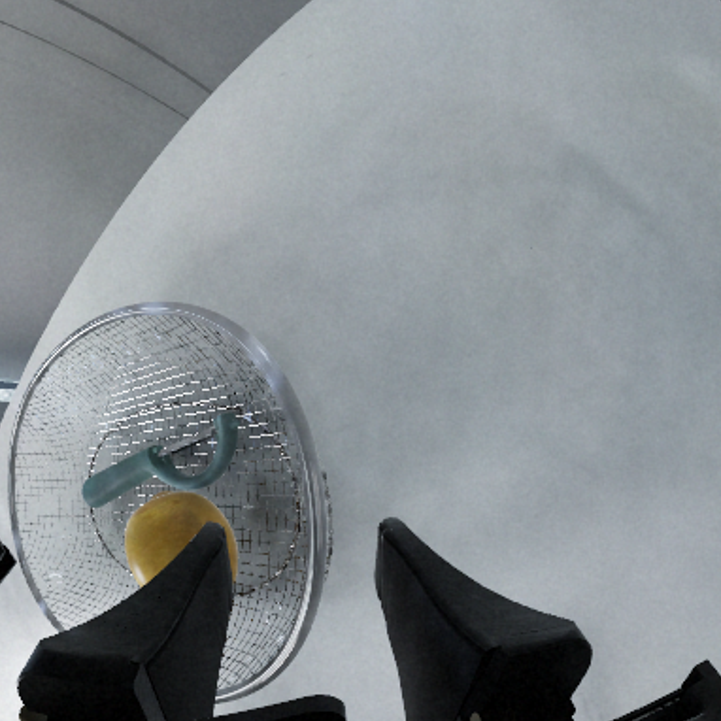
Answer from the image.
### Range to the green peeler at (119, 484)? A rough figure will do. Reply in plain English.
24 cm or so.

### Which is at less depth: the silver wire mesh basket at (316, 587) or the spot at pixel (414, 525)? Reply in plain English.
The silver wire mesh basket at (316, 587), it seems.

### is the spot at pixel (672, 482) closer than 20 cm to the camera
Yes.

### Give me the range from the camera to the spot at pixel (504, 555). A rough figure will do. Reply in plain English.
Roughly 16 cm.

